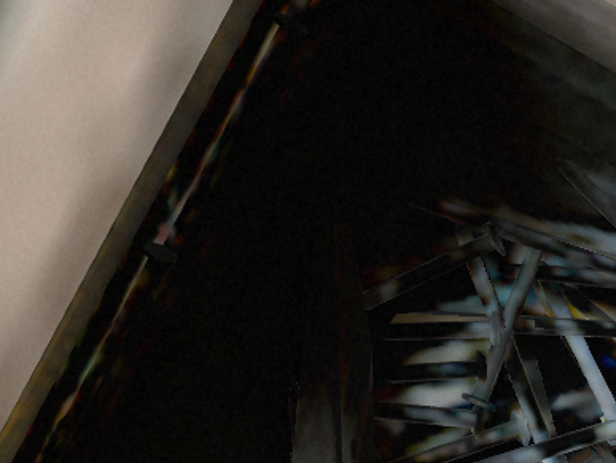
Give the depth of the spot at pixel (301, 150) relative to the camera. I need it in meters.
0.096
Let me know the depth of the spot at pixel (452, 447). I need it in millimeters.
104
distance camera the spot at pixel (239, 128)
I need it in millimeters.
92
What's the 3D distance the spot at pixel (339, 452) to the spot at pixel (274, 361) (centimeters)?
1.4
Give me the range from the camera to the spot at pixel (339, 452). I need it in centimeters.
8.9
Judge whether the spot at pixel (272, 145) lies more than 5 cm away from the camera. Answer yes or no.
yes
